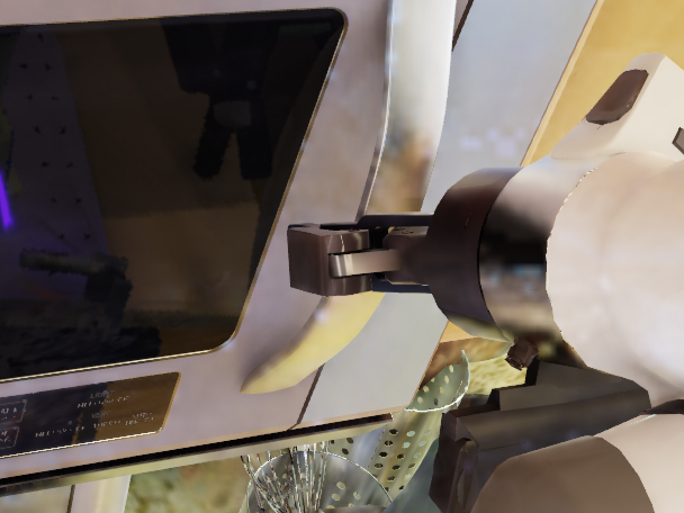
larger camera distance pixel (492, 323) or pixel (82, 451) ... pixel (82, 451)
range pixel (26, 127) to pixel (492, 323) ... 217 mm
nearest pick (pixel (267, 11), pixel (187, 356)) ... pixel (267, 11)
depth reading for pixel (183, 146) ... 911 mm
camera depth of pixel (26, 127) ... 860 mm
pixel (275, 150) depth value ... 940 mm
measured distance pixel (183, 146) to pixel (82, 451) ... 215 mm
